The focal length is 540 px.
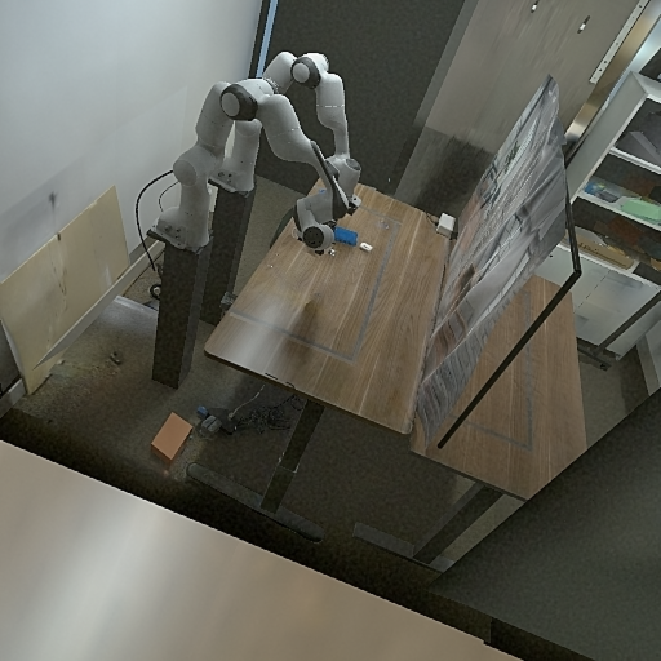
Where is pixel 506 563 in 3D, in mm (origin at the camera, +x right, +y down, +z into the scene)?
(671, 887, 2044)

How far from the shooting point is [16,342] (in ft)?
7.362

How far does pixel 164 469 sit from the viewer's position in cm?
237.1

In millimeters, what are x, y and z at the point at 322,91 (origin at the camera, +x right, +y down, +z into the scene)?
(-33, -928, 2081)

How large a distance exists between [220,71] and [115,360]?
201.5 centimetres

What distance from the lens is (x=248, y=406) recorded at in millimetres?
2735

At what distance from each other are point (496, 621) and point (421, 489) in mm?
644

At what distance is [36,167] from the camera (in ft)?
6.655

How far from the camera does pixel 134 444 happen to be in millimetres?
2410

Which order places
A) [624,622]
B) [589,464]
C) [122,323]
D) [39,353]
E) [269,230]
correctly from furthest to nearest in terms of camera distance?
[269,230] > [122,323] > [39,353] > [624,622] > [589,464]

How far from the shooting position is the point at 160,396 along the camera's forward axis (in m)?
2.620

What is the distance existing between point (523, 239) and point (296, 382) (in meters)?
0.833

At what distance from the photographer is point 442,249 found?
8.658 feet

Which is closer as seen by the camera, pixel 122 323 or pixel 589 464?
pixel 589 464

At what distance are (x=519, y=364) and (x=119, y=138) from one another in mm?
2136

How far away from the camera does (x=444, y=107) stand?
3609 millimetres

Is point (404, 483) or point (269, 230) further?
point (269, 230)

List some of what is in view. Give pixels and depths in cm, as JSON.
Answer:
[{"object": "orange box", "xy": [173, 439], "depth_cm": 241.4}]
